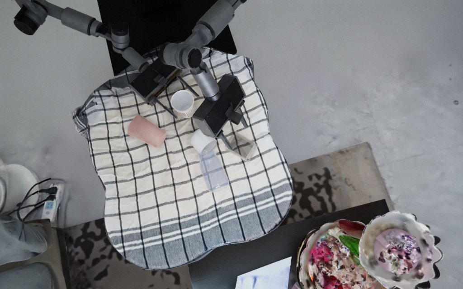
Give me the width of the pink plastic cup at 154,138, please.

6.7cm

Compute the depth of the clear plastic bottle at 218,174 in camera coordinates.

108.3cm

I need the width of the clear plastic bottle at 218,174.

6.8cm

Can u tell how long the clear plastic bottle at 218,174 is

13.2cm

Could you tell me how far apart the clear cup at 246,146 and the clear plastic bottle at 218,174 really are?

12.3cm

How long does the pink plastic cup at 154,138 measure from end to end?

11.9cm

